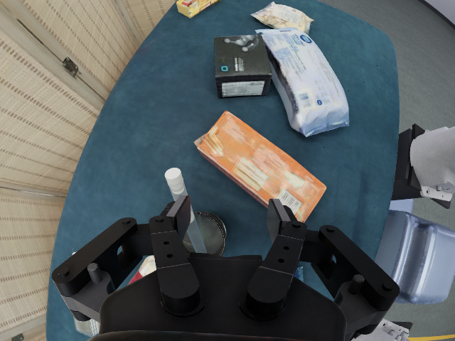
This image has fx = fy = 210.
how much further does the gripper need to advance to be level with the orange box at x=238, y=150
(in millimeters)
207 mm

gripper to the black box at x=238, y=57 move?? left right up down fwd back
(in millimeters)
Right: 11 mm / up: 177 mm / forward: 254 mm

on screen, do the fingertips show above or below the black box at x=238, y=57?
Below

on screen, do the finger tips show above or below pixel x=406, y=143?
Below

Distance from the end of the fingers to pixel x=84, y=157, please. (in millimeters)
424 mm

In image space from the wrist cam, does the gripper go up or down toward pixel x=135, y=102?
Up

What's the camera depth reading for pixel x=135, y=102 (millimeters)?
428 mm

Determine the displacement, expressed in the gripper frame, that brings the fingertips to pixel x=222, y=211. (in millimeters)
Left: 17 mm / down: 103 mm / forward: 210 mm

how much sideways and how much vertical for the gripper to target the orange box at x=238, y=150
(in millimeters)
Right: 11 mm / up: 10 mm

